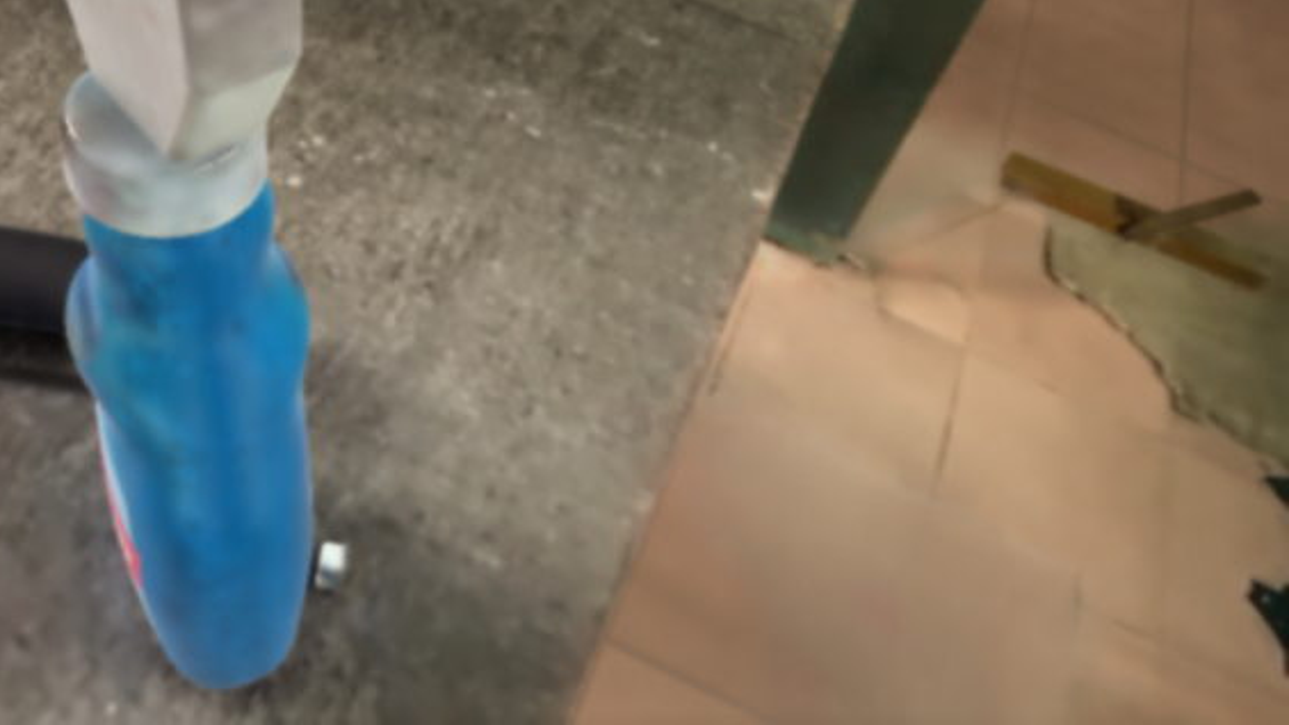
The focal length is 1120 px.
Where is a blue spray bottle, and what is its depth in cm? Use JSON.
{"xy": [197, 520], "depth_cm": 25.1}
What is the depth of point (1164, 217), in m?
1.636
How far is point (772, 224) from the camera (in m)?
1.486
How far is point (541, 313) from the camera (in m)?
0.445
